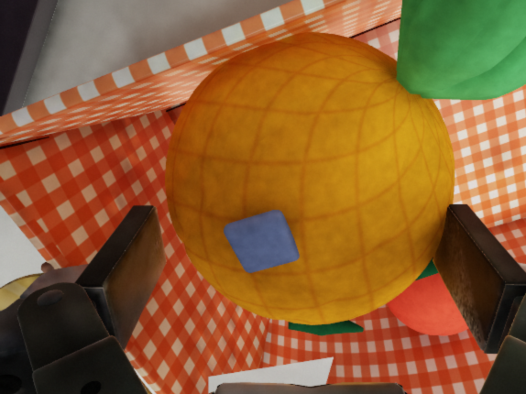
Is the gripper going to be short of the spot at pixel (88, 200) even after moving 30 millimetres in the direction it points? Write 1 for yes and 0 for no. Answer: 0
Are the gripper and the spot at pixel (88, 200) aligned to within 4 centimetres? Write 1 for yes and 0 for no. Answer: 0
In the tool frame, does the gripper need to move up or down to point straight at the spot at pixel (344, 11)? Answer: up
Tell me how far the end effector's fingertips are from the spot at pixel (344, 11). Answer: 64 millimetres
